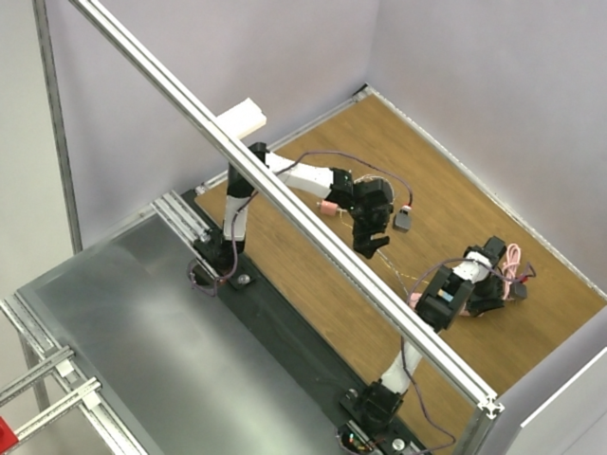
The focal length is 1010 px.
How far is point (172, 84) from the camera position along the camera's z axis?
5.992ft

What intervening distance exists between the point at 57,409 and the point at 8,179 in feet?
5.189

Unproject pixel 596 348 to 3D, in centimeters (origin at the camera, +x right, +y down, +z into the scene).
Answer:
(58.2, 24.0, 201.4)

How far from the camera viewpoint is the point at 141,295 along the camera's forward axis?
271.1 cm

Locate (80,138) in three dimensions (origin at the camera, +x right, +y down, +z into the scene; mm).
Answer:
(-548, -218, 2484)

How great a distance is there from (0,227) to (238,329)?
4.648 feet

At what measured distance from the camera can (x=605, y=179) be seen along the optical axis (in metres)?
2.629

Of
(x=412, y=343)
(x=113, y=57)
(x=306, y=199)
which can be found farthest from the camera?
(x=306, y=199)

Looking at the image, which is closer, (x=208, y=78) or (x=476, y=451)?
(x=476, y=451)

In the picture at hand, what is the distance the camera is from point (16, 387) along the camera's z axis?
2.499m

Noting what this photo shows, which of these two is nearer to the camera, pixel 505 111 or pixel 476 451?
pixel 476 451

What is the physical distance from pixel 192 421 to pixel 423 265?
0.794m

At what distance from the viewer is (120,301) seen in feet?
8.835

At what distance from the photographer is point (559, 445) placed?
2.275m

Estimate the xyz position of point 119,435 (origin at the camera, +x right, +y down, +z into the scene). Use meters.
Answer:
(-0.449, 0.509, 2.477)

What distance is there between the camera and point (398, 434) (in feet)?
8.275

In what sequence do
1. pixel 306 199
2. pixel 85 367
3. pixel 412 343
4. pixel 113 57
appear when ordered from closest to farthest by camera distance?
pixel 412 343 → pixel 113 57 → pixel 85 367 → pixel 306 199

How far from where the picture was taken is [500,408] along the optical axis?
1498mm

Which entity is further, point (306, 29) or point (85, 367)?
point (306, 29)

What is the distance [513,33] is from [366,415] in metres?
1.050

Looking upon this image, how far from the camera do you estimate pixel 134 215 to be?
2889 millimetres

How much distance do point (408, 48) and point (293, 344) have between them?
0.964 meters

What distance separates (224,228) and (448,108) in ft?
2.666
